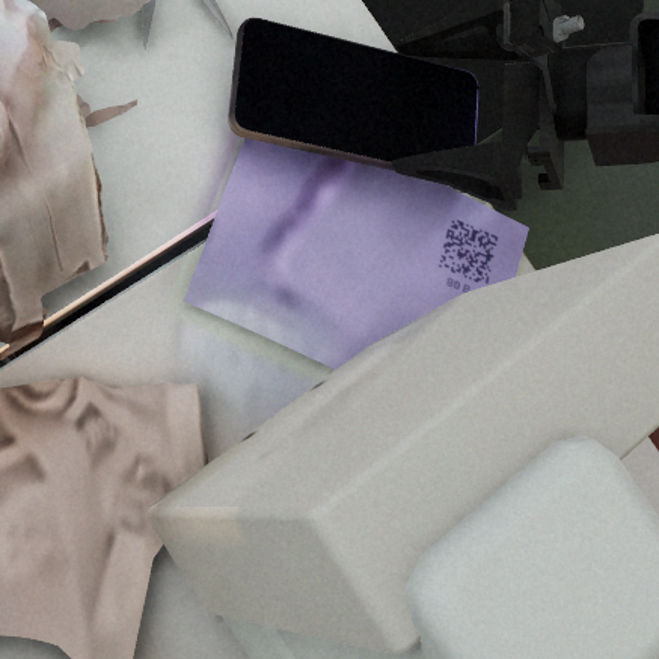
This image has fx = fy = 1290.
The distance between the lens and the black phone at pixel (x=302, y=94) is 0.794 meters.
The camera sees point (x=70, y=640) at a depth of 0.683 meters.
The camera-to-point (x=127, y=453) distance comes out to 0.726 meters.
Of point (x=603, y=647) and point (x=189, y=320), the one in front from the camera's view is point (x=603, y=647).
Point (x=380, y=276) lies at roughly 0.825 meters from the camera.
